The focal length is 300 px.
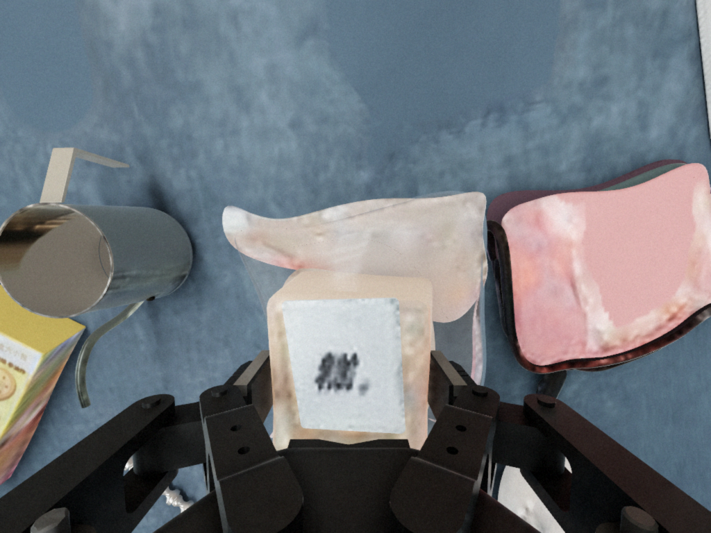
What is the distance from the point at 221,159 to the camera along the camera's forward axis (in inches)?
9.51

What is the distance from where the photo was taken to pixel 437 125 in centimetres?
24.3

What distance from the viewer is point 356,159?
0.801 ft

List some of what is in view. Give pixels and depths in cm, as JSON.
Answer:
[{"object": "metal container", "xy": [130, 266], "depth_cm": 18.4}]

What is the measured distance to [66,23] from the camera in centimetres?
22.8

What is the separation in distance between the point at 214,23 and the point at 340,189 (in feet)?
0.511

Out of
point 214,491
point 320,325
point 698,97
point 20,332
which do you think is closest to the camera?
point 214,491

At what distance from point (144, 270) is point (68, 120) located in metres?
0.151

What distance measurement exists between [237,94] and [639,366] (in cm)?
41.2

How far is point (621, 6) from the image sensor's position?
23.6 centimetres

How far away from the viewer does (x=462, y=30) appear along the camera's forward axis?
0.773 ft

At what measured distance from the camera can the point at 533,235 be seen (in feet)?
0.746

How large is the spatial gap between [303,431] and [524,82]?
0.952 feet

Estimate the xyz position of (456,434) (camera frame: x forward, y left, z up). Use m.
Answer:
(0.071, -0.024, -0.039)

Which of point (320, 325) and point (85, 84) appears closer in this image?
point (320, 325)

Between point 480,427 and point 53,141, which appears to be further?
point 53,141

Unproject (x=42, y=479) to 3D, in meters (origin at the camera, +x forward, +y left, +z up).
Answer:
(0.064, 0.066, -0.045)

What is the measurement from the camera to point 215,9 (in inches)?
9.04
